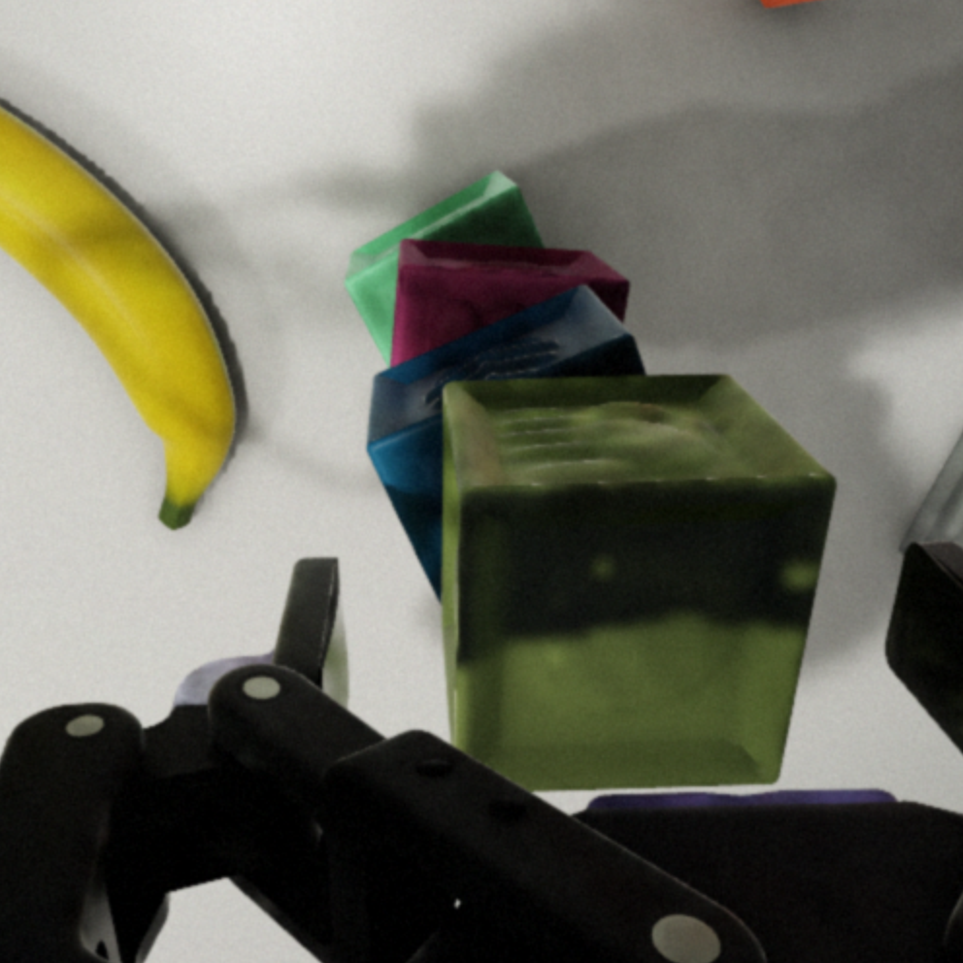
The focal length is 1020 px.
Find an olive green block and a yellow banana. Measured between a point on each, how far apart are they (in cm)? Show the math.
Olive green block: pixel (635, 527), depth: about 15.0 cm
Yellow banana: pixel (197, 426), depth: about 33.0 cm
Offset in the image plane: about 11.1 cm
Depth offset = 33.0 - 15.0 = 18.0 cm
Total distance = sqrt(offset in the image plane^2 + depth offset^2) = sqrt(11.1^2 + 18.0^2) = 21.1 cm
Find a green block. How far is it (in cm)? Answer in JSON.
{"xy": [365, 276], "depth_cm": 28.5}
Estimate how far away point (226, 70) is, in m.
0.309
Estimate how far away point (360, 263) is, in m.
0.310
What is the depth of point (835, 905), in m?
0.086
